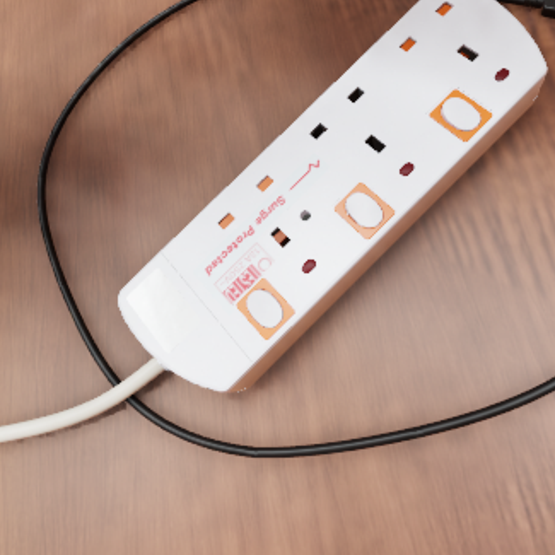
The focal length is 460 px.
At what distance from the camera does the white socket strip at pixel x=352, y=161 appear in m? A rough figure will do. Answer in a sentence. I'd say 0.18 m.
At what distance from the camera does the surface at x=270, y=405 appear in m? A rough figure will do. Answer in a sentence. I'd say 0.20 m.
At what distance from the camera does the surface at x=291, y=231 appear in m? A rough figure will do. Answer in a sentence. I'd say 0.18 m.
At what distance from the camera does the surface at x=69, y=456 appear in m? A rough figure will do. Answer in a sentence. I'd say 0.22 m.
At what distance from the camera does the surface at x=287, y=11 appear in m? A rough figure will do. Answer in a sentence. I'd say 0.23 m.
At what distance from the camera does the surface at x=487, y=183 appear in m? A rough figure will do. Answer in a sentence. I'd say 0.19 m.
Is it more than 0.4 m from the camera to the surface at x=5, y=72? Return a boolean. false
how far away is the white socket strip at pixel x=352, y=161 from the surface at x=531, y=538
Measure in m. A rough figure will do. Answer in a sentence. That's roughly 0.15 m.
